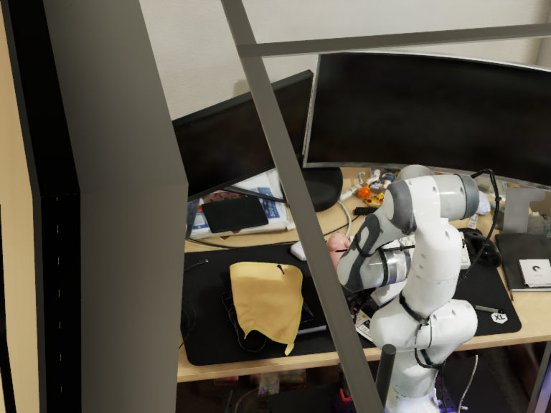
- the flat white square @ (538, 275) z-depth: 4.3 m
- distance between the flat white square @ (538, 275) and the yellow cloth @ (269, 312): 0.8 m
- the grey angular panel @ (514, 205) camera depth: 4.4 m
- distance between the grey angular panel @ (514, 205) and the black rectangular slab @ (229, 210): 0.8 m
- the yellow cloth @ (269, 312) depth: 4.1 m
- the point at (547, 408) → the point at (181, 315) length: 1.4 m
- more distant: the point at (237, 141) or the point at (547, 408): the point at (547, 408)
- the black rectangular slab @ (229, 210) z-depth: 4.4 m
